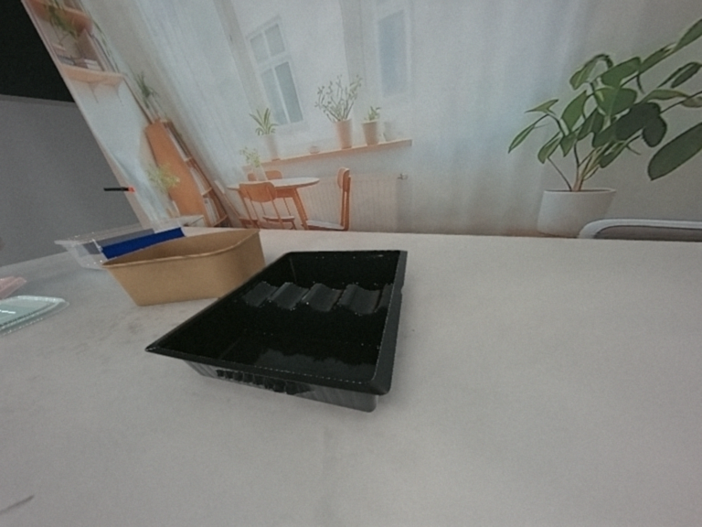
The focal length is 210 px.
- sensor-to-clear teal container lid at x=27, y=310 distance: 27.1 centimeters
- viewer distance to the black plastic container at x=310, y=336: 16.5 centimeters
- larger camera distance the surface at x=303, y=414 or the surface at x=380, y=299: The surface at x=380, y=299
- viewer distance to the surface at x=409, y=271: 25.1 centimeters
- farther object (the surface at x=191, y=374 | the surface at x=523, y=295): The surface at x=523, y=295
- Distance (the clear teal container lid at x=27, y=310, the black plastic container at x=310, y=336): 40.2 centimeters
